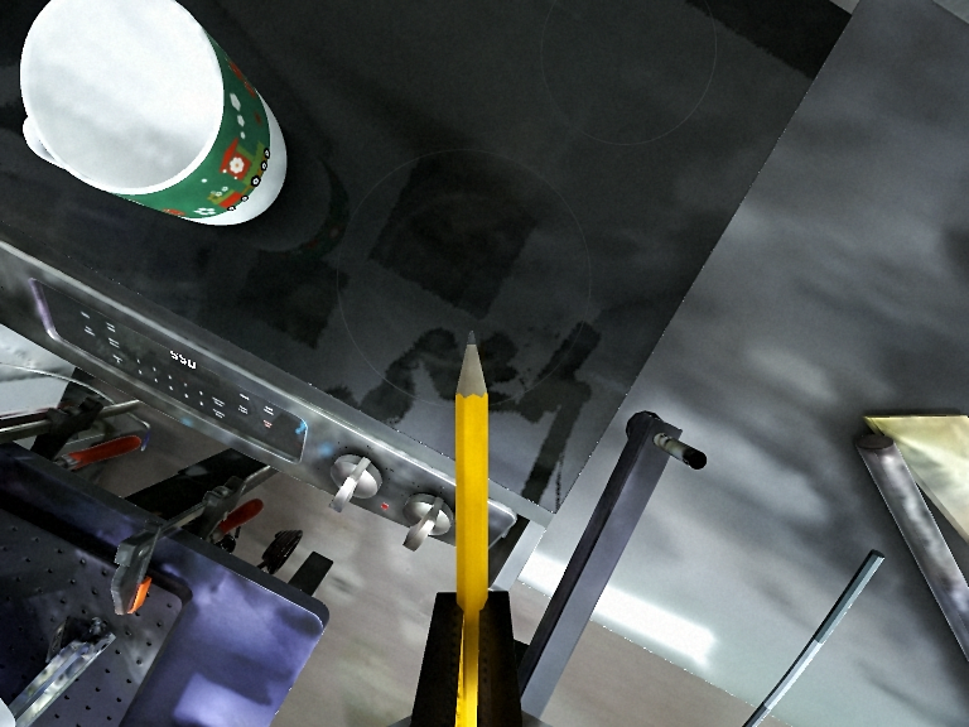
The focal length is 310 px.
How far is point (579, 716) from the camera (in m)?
1.358
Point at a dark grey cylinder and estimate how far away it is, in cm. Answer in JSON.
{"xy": [955, 602], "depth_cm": 30.0}
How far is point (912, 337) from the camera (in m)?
0.298
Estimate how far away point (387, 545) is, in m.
1.287
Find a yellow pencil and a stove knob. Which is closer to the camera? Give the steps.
Yellow pencil: at (476, 593), depth: about 7.1 cm
Stove knob: at (356, 472), depth: about 28.7 cm
Compare the depths: 7.1 < 28.7
Answer: yellow pencil
